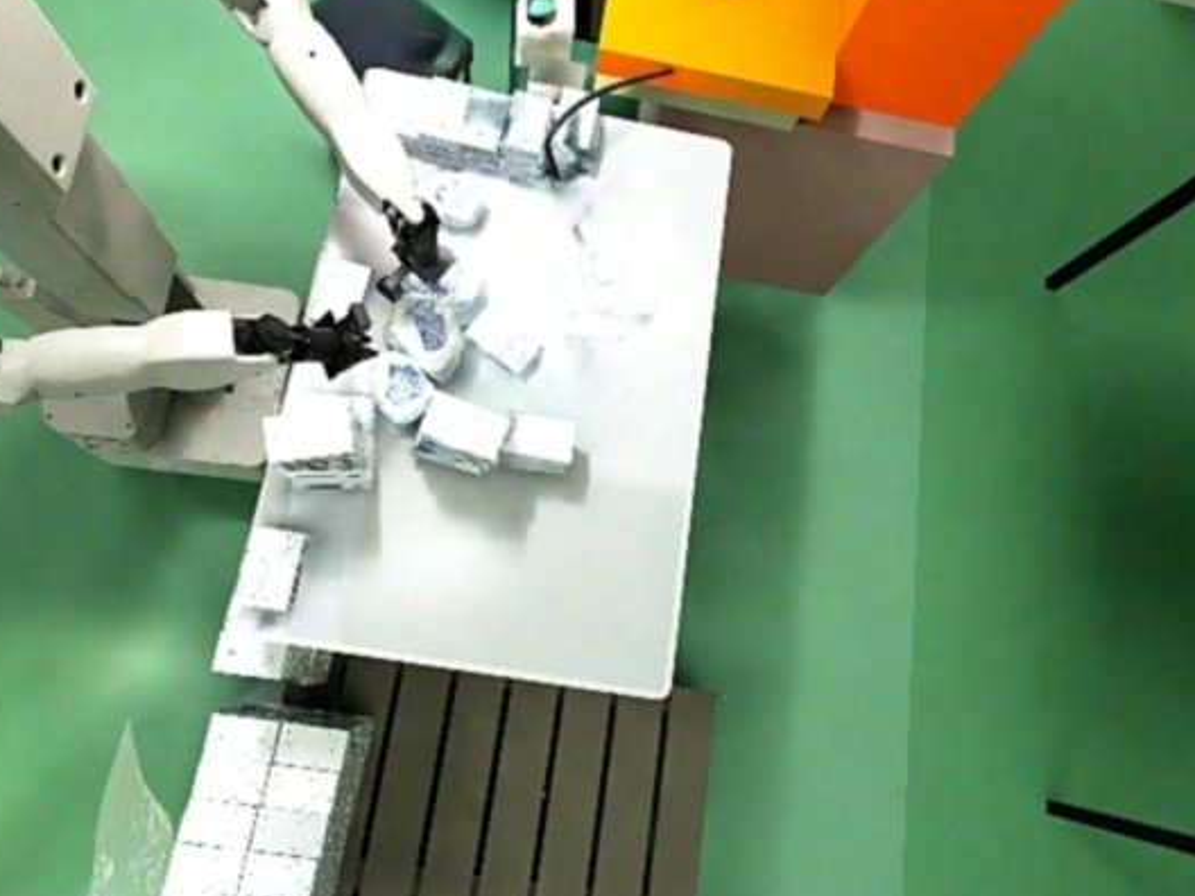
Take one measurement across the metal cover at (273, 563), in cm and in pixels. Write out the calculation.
Actual size ≈ 13.5 cm
Edge pixels: (264, 608), (280, 531)
Apparent size = √((280 - 264)² + (608 - 531)²) = 79 px
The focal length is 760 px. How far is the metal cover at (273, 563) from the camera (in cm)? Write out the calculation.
Depth = focal length × actual size / apparent size = 760 × 13.5 / 79 = 129.9 cm
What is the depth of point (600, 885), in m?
1.89
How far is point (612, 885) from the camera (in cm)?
189.2
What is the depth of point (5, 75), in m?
0.93
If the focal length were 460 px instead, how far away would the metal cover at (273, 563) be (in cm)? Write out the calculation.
Depth = focal length × actual size / apparent size = 460 × 13.5 / 79 = 78.6 cm
